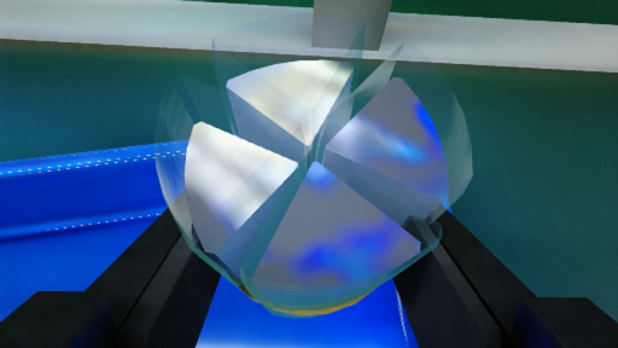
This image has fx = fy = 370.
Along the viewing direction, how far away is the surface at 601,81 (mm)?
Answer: I'd estimate 214 millimeters.
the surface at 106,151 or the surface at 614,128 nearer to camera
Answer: The surface at 106,151 is the nearer one.
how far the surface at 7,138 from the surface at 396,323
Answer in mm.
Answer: Looks like 206 millimeters.
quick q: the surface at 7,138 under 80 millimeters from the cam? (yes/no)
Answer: no
